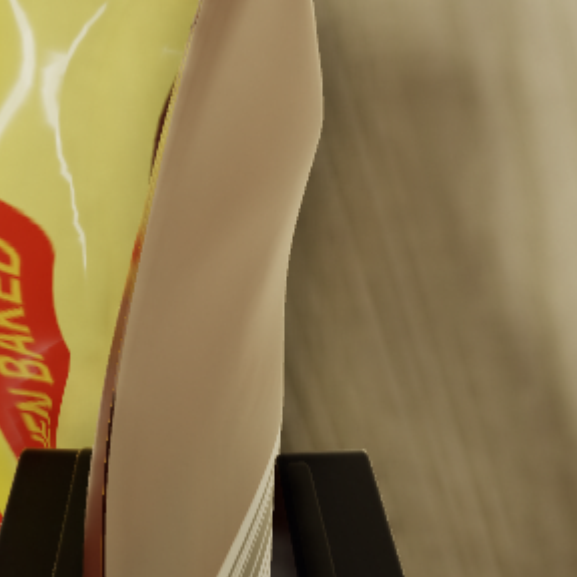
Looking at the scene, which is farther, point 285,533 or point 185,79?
point 285,533

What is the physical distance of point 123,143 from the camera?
0.275 feet

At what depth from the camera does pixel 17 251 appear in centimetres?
9.0

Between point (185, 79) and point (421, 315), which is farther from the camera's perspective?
point (421, 315)

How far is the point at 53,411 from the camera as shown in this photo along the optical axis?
0.10 meters

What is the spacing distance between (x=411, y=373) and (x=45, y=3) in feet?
0.20

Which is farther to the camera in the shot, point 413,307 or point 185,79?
point 413,307

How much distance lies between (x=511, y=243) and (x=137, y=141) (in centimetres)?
4.5

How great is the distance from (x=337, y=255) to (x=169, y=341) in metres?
0.05

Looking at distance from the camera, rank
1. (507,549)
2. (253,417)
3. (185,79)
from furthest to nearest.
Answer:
(507,549) → (253,417) → (185,79)

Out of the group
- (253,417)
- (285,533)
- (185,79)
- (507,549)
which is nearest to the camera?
(185,79)

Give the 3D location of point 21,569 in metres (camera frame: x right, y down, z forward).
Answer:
(-0.018, 0.019, 0.072)

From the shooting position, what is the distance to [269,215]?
3.63 inches

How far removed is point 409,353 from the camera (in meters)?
0.12

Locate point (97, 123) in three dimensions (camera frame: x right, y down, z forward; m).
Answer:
(-0.015, -0.013, 0.085)

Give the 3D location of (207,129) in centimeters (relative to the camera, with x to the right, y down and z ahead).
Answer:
(-0.5, -1.0, 6.7)

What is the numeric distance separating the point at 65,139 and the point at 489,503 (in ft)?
0.23

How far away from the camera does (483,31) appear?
0.10 m

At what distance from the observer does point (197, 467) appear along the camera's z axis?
3.59 inches

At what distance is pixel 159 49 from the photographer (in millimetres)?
81

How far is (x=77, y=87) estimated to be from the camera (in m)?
0.09

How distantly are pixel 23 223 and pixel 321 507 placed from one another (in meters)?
0.03
